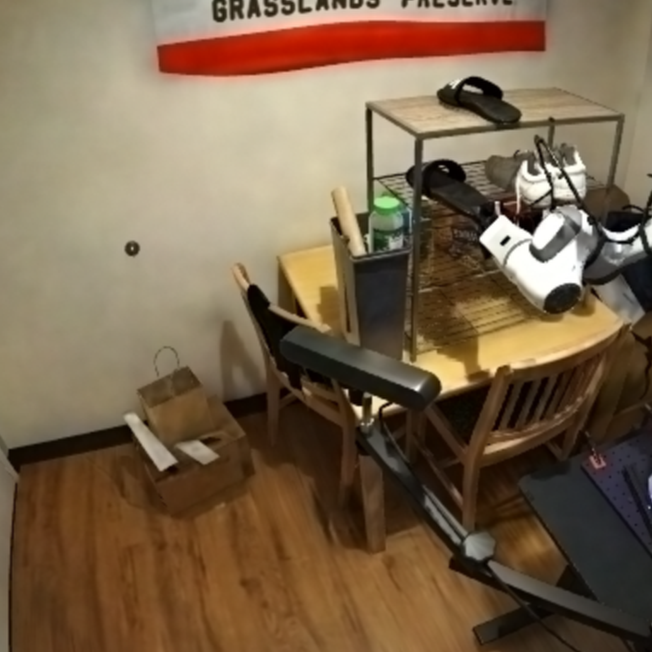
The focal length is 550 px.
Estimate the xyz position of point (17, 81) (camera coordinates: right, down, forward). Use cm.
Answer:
(-94.6, -70.9, 136.4)

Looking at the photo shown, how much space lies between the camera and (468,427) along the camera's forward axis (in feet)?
5.398

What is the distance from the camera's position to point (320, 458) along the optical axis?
217.5 cm

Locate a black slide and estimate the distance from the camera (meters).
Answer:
(463, 200), 1.149 meters

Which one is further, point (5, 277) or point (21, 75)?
point (5, 277)

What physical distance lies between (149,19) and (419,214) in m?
0.997

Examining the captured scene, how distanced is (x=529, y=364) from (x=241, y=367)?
50.59 inches

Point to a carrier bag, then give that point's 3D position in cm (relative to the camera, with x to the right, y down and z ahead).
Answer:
[164, 413], at (-56.9, 30.9, 186.4)

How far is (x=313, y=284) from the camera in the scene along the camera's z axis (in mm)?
1794

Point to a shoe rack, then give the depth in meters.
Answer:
(560, 103), 1.282 meters

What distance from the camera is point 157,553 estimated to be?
184.7 cm

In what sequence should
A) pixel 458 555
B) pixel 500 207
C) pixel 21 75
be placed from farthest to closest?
1. pixel 21 75
2. pixel 500 207
3. pixel 458 555

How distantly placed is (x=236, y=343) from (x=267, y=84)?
1005mm

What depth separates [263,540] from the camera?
74.19 inches

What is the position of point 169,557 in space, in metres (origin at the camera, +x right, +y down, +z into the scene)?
(-0.581, 0.838, 1.835)

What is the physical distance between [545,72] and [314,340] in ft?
5.930

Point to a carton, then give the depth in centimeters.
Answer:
(205, 461), 189.6 centimeters

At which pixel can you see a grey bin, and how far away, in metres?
(381, 314), 1.346 metres

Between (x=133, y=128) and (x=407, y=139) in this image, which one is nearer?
(x=133, y=128)

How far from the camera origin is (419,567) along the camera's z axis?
174.9cm

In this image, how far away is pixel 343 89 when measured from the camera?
168.3 centimetres

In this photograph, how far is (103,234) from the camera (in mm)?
1739

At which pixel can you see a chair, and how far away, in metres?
(529, 400), 1.400 metres
